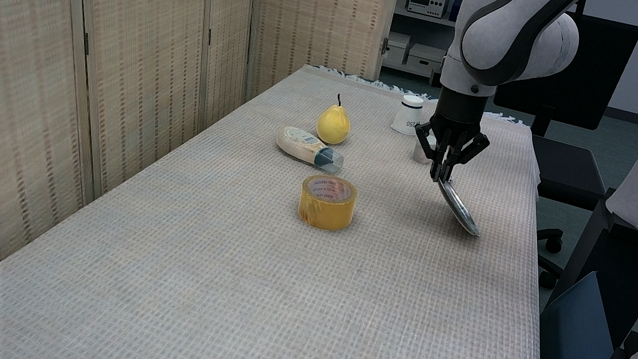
Operator: Estimate the distance that separates the metal plate at (470, 224) and the yellow pear at (335, 119). No need to be exact.
Robot: 37 centimetres
Operator: I'd like to know the distance between pixel (361, 262) and the squeeze bottle at (288, 140). No need to be exact.
Robot: 36 centimetres
Operator: If you measured from the camera, how much farther would the yellow pear at (335, 119) be than pixel (453, 104)? No need to be exact.
Robot: 33 centimetres
Operator: Give the depth of the metal plate at (470, 224) relative to the camera. No need to be exact.
Robot: 97 centimetres
Operator: What's the z-distance of the squeeze bottle at (288, 140) from the camera? No need to be exact.
Robot: 109 centimetres
